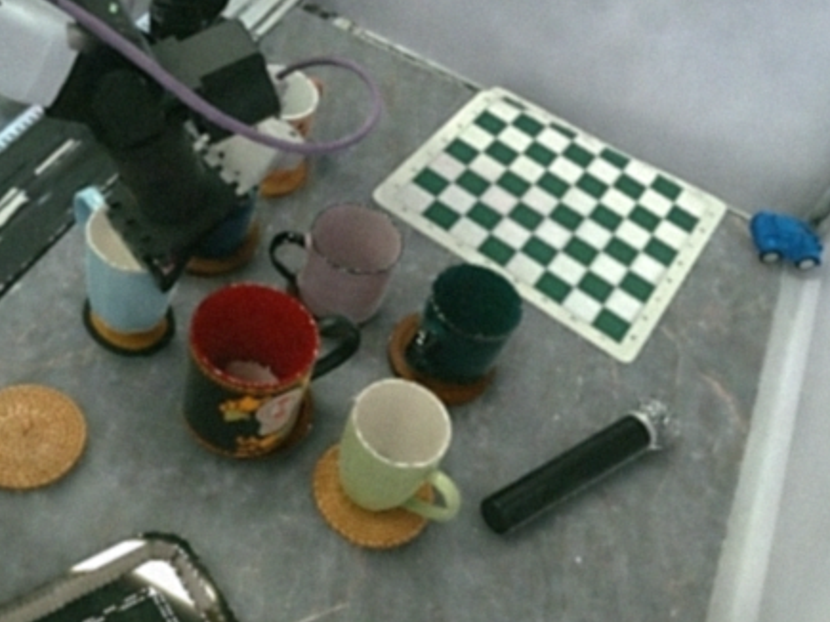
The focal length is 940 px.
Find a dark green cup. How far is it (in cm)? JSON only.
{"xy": [470, 298], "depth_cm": 92.3}
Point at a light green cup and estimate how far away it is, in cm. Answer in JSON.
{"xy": [390, 428], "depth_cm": 82.6}
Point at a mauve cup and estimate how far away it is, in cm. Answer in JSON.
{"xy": [336, 283], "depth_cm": 87.1}
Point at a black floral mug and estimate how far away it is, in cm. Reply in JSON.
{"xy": [241, 409], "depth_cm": 74.7}
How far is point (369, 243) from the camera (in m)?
0.936
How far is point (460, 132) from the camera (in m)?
1.151
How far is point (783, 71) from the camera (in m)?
1.095
